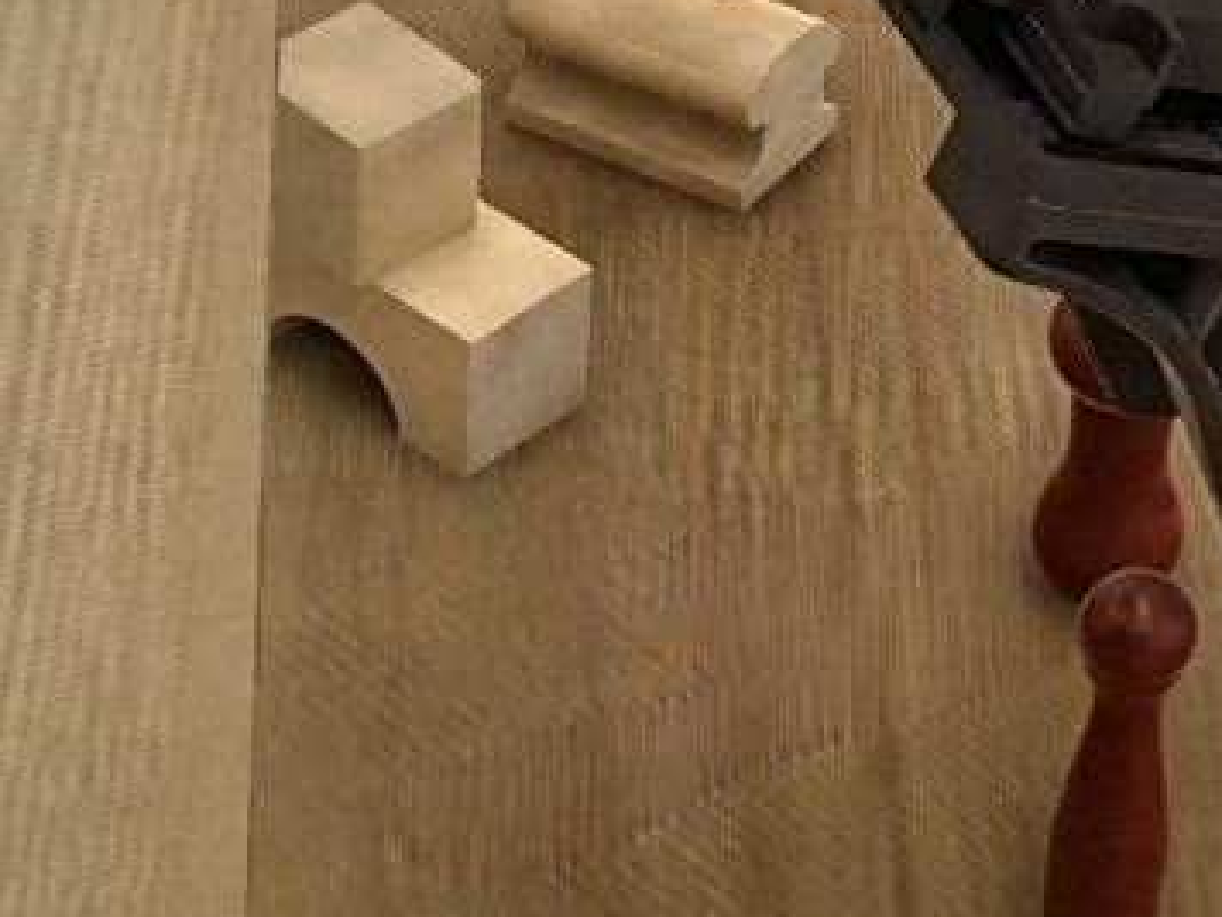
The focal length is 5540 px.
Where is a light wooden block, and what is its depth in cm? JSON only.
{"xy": [657, 46], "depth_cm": 97.0}
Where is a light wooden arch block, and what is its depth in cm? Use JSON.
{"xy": [478, 393], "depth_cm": 90.6}
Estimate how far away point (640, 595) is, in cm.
89.9
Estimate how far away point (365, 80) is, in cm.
90.0
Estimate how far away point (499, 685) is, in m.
0.878
